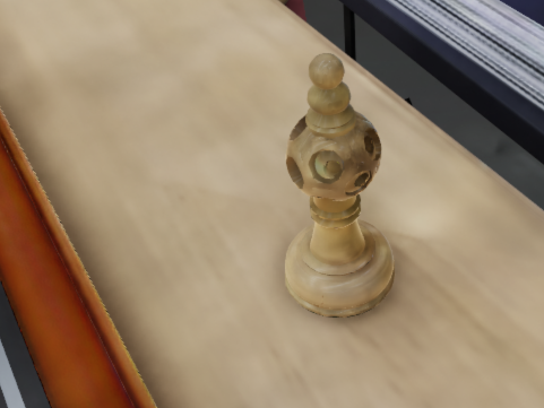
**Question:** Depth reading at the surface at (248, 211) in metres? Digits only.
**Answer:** 0.219

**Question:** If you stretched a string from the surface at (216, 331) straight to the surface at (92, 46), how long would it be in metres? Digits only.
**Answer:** 0.157

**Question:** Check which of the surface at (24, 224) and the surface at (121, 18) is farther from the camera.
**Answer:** surface at (121, 18)

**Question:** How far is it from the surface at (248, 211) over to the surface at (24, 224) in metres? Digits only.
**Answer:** 0.062

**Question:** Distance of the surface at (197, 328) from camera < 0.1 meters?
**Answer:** nope

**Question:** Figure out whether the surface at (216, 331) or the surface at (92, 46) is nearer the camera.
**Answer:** surface at (216, 331)

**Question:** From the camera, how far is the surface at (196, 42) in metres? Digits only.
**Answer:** 0.291

